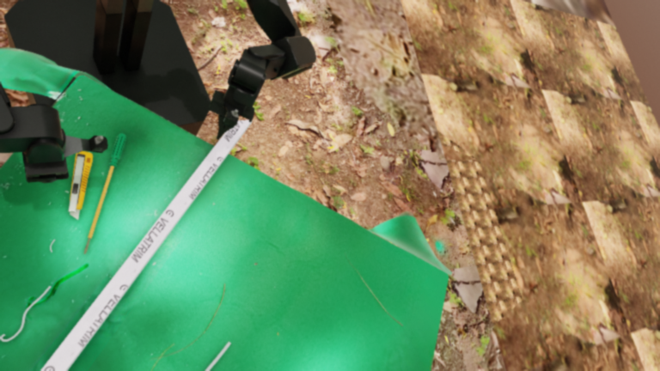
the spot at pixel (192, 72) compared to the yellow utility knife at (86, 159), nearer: The yellow utility knife at (86, 159).
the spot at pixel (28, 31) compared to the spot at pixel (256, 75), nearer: The spot at pixel (256, 75).
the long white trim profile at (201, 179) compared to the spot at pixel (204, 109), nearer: The long white trim profile at (201, 179).
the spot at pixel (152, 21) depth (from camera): 1.89 m.
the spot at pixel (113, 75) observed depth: 1.73 m.
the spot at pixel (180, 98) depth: 1.83 m.
